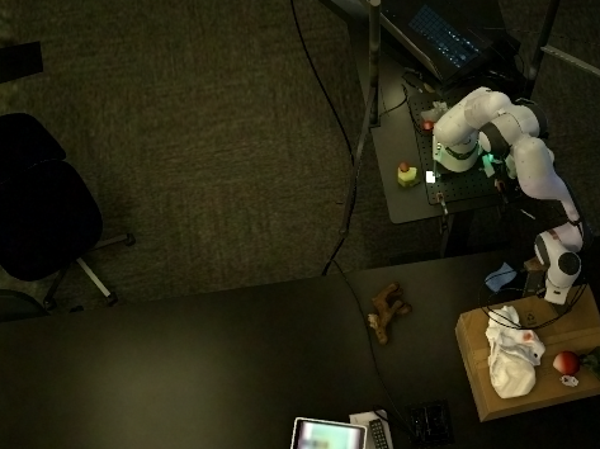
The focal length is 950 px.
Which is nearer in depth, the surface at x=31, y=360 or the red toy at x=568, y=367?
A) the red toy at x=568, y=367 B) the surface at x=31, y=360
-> A
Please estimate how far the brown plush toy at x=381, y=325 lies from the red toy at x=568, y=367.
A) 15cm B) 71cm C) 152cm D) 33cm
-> B
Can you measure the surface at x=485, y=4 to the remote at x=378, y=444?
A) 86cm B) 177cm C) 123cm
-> B
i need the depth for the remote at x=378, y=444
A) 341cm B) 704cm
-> A
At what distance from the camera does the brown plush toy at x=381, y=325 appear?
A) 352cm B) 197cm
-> A
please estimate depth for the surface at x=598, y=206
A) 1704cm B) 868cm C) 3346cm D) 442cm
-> D
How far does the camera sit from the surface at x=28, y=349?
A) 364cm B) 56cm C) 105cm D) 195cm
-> A
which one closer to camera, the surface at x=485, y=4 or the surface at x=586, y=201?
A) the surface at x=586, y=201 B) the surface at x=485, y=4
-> B
